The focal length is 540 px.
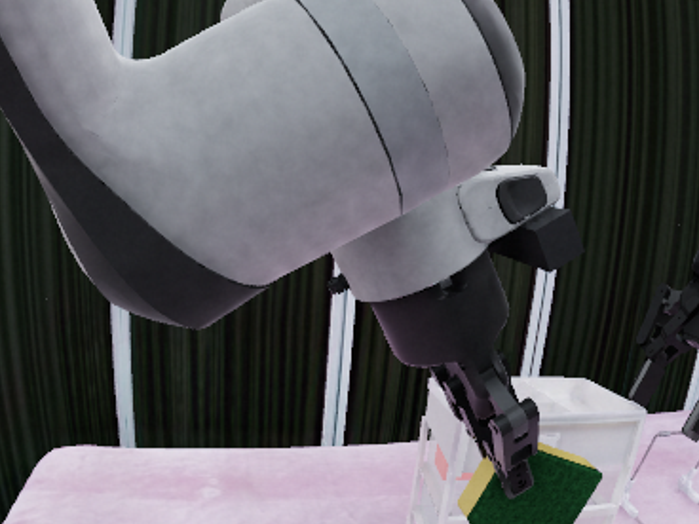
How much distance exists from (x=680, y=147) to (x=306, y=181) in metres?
1.339

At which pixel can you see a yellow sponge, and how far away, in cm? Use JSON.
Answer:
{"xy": [487, 511], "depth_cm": 33.6}

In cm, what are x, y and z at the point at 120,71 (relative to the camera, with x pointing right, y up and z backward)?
(-7.0, 6.2, -15.4)

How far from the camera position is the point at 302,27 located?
15.6 centimetres

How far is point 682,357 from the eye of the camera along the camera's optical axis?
1244 mm

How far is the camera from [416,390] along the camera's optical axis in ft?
4.128

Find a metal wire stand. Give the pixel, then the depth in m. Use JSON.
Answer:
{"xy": [696, 498], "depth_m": 0.706}

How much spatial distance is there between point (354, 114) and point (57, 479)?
30.52 inches

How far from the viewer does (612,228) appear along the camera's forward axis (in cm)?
123.8

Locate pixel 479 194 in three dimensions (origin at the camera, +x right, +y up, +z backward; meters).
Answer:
(0.067, 0.035, -0.272)

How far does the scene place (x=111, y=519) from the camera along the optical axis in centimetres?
61.4

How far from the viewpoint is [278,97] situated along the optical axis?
0.152 m

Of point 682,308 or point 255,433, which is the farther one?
point 255,433

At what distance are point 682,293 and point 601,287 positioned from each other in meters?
0.917

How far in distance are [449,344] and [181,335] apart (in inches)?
37.84

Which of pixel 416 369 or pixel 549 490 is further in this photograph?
pixel 416 369

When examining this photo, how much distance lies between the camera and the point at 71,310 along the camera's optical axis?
3.153 ft

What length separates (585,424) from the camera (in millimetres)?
485

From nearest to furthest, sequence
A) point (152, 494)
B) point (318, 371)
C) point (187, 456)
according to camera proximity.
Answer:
point (152, 494) < point (187, 456) < point (318, 371)
